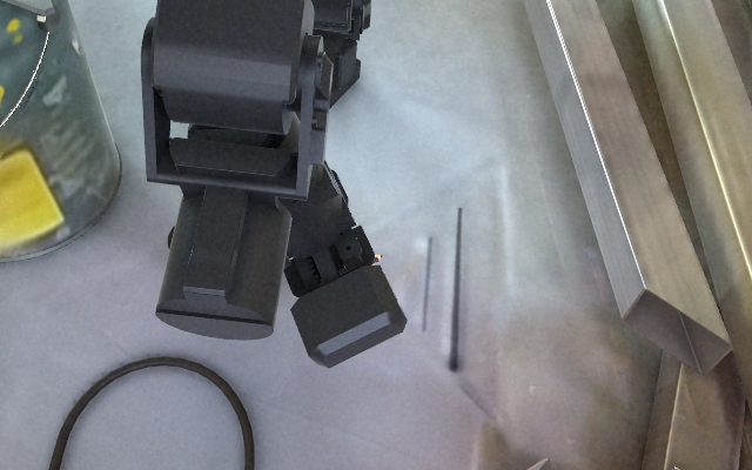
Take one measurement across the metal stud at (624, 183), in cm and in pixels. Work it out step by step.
True size ≈ 6.3 cm
Endpoints: (585, 199), (662, 168)
Apparent size = sqrt((662 - 585)^2 + (199 - 168)^2) = 83 px
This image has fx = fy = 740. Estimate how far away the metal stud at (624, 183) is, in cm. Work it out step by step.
Distance = focal length * true size / apparent size = 740 * 6.3 / 83 = 56.2 cm
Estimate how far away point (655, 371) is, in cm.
57.1
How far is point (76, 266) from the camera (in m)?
0.585
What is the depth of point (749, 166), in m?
0.572
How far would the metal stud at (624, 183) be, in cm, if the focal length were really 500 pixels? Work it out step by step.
Distance = focal length * true size / apparent size = 500 * 6.3 / 83 = 38.0 cm
